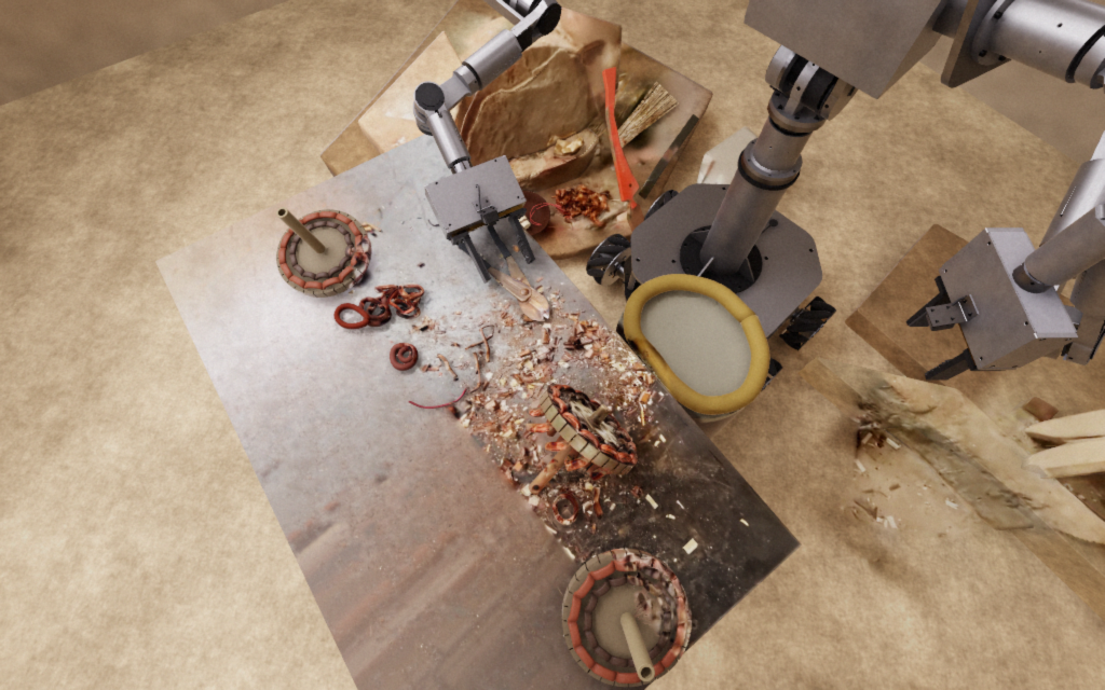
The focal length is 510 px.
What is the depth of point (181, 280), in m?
0.873
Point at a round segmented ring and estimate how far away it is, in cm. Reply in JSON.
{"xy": [631, 590], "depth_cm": 61.2}
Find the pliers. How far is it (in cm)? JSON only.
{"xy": [522, 292], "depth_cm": 84.8}
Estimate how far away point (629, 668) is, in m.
0.607
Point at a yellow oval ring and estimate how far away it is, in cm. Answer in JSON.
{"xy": [684, 283], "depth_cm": 122.3}
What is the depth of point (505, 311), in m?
0.852
